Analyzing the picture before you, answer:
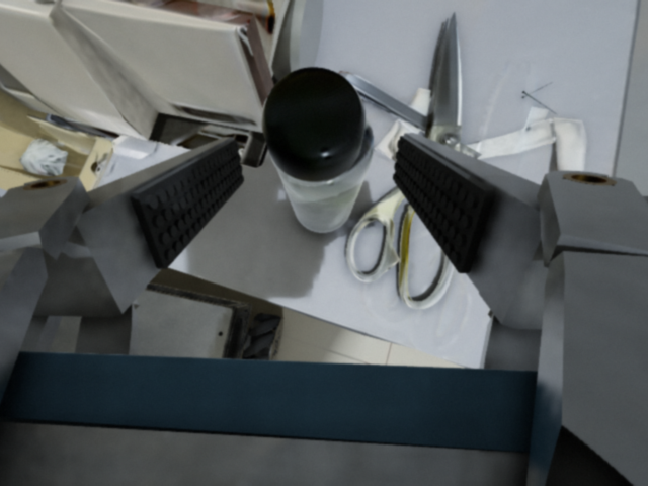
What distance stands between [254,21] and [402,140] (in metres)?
0.093

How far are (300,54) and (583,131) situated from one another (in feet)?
0.717

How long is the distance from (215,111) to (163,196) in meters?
0.153

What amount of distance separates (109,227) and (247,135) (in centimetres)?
19.4

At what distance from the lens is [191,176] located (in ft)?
0.249

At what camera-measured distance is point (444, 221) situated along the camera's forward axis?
0.231ft

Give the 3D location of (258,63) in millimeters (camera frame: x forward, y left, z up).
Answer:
(142, 36, 97)

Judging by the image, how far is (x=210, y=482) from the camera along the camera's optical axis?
1.4cm

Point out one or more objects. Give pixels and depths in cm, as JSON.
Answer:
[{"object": "narrow white strip", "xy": [570, 159], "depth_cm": 21.3}, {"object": "scissors", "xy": [444, 81], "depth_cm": 21.5}, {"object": "metal tweezers", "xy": [405, 113], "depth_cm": 21.7}, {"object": "small bottle", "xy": [312, 211], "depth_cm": 14.6}]

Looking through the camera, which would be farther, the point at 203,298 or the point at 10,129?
the point at 203,298

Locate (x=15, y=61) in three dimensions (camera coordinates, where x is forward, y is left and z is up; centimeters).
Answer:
(15.1, 19.0, 11.1)

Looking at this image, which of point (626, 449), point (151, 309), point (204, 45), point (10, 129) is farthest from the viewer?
point (151, 309)

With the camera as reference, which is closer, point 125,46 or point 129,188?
point 129,188

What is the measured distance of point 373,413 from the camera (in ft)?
0.056

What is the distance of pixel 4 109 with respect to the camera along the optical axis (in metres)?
0.193

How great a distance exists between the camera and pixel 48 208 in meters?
0.034

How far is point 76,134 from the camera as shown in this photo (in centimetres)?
21.2

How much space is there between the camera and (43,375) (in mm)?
19
